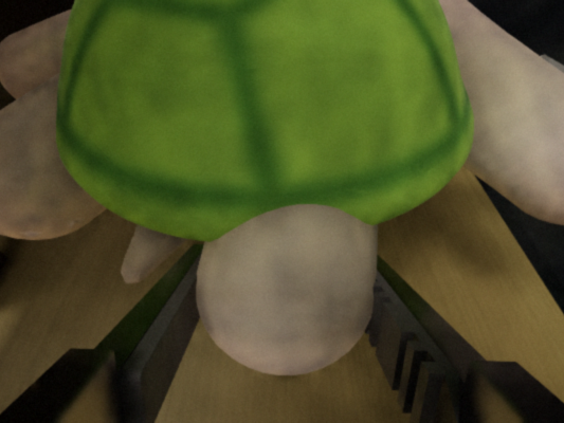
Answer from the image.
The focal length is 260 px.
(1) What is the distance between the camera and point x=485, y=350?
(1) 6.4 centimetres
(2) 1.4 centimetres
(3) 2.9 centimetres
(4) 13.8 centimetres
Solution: 4
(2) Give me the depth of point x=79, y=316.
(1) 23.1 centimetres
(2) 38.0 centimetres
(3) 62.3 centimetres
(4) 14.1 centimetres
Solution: 4
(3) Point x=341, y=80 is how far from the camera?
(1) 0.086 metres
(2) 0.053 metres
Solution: 2
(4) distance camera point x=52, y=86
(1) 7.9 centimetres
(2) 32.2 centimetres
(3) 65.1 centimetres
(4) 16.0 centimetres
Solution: 1
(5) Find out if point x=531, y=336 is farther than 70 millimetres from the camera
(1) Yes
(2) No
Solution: 1
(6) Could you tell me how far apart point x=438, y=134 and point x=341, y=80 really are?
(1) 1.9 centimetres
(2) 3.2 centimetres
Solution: 2
